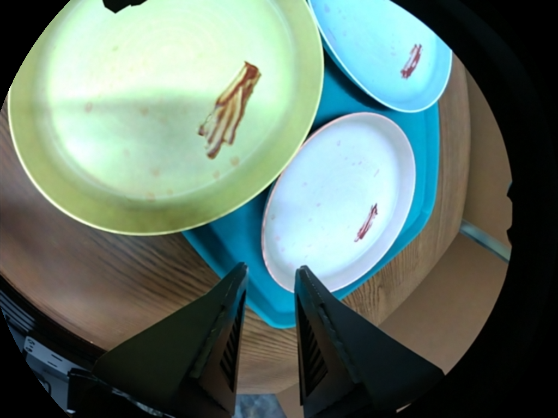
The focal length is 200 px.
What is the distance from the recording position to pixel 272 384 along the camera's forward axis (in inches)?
15.33

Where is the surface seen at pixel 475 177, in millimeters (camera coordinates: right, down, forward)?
(497, -79, 338)

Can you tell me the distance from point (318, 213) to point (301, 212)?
0.71 inches

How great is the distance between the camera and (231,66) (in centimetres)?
9.7

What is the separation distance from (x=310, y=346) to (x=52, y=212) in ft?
0.638

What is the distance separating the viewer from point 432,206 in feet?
0.849

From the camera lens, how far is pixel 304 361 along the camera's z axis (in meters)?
0.067

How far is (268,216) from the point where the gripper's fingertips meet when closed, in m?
0.065

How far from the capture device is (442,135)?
0.763 ft

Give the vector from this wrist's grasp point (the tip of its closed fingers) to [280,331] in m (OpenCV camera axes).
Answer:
(0.005, 0.145, 0.161)

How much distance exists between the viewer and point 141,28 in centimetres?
6.0

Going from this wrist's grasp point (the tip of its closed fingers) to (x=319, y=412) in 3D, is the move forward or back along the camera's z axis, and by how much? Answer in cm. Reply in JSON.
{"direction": "back", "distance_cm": 5.8}

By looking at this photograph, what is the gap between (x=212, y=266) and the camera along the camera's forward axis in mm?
142

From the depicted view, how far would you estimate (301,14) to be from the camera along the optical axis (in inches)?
3.52

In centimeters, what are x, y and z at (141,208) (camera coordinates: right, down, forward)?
(-7.7, 0.0, 9.6)

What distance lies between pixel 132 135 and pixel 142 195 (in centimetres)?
3.4

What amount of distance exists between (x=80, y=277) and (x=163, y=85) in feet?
0.574

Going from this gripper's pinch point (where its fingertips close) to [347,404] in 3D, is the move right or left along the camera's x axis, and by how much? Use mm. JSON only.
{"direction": "right", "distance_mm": 20}

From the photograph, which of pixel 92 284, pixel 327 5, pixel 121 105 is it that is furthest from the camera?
pixel 92 284

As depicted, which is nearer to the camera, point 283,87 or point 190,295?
point 283,87

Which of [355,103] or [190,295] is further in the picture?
[190,295]

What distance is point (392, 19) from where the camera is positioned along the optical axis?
11.0 centimetres

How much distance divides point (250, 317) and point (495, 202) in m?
0.609

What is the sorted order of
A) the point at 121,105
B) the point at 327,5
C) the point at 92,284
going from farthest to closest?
the point at 92,284 > the point at 327,5 > the point at 121,105

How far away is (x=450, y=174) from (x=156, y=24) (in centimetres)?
46.4

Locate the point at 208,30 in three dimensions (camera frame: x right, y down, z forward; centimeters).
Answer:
(-4.1, -10.3, 8.0)
